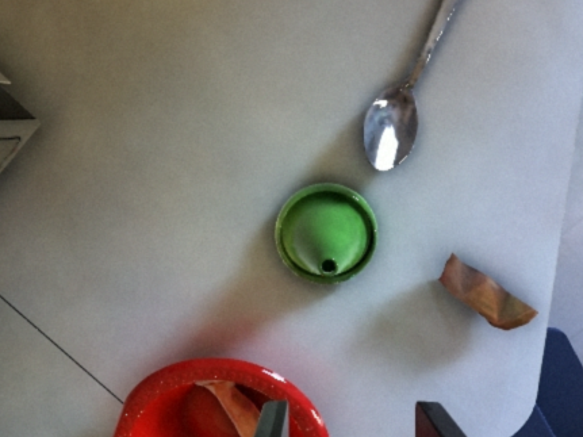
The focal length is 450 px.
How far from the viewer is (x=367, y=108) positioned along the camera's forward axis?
29.5 centimetres

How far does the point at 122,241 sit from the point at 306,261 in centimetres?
14.3

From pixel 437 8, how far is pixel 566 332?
41.88 inches

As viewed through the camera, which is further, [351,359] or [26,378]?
[26,378]

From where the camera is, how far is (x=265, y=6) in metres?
0.286

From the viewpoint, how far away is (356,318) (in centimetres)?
32.8

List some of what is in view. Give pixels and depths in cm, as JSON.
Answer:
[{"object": "brown packet", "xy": [482, 299], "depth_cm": 29.4}, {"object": "silver spoon", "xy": [395, 129], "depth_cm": 29.0}, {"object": "green cone funnel", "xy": [313, 215], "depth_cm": 28.3}]

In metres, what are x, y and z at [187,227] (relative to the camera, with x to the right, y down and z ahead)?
(-0.073, 0.007, 0.323)

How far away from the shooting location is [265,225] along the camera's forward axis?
1.042 ft

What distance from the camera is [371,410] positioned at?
34.4 cm

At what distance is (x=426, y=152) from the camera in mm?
298

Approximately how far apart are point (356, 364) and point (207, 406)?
11.9cm

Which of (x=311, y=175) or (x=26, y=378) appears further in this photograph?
(x=26, y=378)

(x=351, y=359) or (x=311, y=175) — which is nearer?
(x=311, y=175)

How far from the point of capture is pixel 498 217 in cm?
30.3

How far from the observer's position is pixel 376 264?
318 mm

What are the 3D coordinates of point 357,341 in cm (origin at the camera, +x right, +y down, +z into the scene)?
(4.9, 9.1, 33.2)

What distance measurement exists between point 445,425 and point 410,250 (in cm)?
21.0
